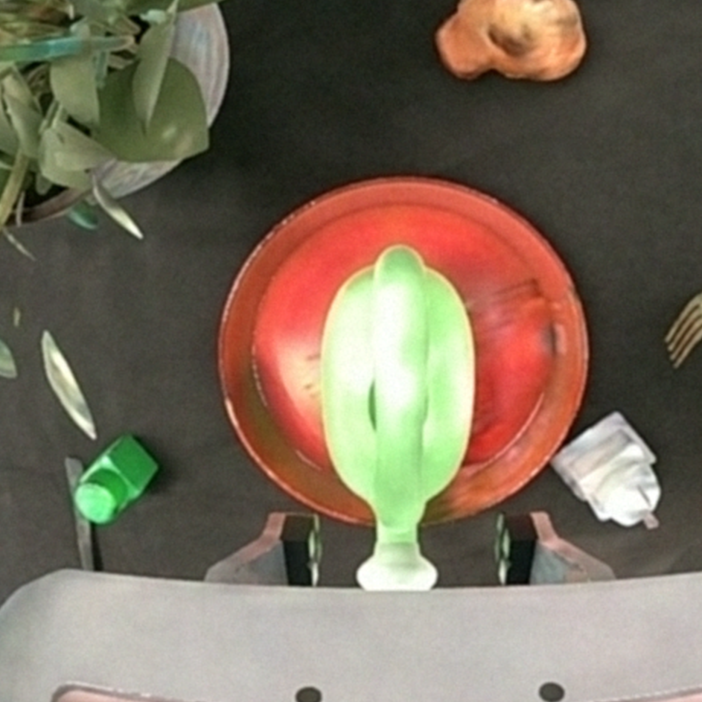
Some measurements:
Query: Okay, pixel column 78, row 60 versus the orange brown plush toy at column 527, row 32: which one's closer to the camera?
Result: Closer: pixel column 78, row 60
Query: Okay, the potted plant at column 104, row 15 versus the light green lobed container at column 387, row 315: which one's closer to the camera?
Result: Closer: the potted plant
Query: Estimate the true distance between the orange brown plush toy at column 527, row 32 and the potted plant at column 104, row 15. Give it in cm.
Result: That's roughly 18.0 centimetres.
Query: Compute the norm of the vector from the green toy block at column 101, row 494 to the white plug adapter at column 617, row 474. Give it in cm.
Result: I get 29.8 centimetres.
Query: Depth to the green toy block at column 101, row 494, please. Give it in cm.
Result: Close to 29.4 centimetres.
